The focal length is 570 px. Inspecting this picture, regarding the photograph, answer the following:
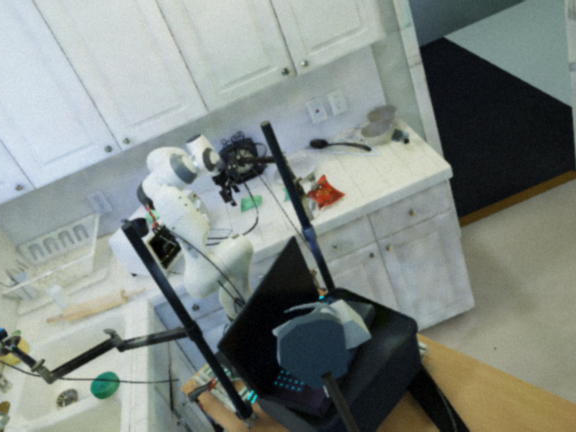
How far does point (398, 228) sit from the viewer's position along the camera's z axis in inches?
93.35

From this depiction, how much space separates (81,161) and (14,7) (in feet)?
1.981

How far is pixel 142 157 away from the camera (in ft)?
8.618

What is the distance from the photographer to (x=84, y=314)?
2.279 m

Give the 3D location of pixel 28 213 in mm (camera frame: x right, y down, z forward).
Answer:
(-1219, -12, 2648)

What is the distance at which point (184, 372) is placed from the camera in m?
2.338

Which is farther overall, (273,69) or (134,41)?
(273,69)

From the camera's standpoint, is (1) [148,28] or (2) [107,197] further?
(2) [107,197]

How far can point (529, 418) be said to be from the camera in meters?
1.481

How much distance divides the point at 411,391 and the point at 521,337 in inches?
47.66

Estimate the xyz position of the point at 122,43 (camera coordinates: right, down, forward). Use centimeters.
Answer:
(-60.4, -62.9, 206.2)

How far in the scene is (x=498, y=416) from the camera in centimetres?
151.3

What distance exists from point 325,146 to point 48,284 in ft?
4.622

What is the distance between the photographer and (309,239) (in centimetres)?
174.1

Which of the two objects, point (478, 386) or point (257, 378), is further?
point (478, 386)

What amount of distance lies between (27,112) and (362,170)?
1356 millimetres

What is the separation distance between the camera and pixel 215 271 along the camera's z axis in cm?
174.8
